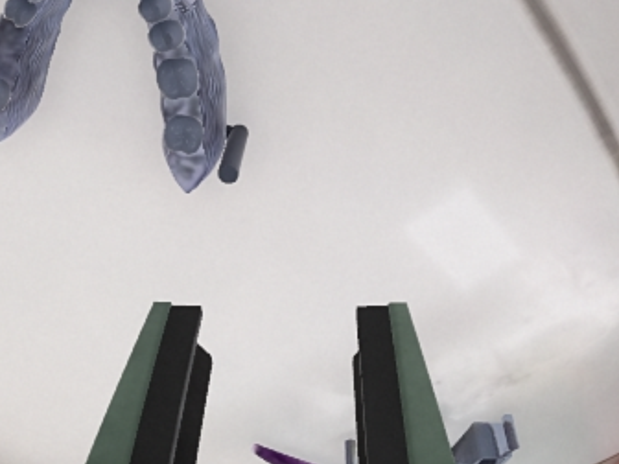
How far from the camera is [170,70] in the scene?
0.116m

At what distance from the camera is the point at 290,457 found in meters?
0.254

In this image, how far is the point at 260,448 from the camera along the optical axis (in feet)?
0.809

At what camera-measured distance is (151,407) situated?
0.101 meters

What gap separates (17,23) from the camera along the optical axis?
0.105m

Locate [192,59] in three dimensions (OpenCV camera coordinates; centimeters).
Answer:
(-2.7, -3.9, 11.7)

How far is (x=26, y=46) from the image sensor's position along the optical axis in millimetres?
114

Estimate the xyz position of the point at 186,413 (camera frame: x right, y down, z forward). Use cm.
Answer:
(-2.8, 4.2, 11.7)

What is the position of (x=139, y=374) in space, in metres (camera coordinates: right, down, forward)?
(-0.036, 0.030, 0.107)

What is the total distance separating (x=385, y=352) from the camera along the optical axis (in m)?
0.113

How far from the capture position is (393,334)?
11.7 cm

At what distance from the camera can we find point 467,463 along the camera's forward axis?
234 millimetres

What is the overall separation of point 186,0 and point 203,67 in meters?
0.016
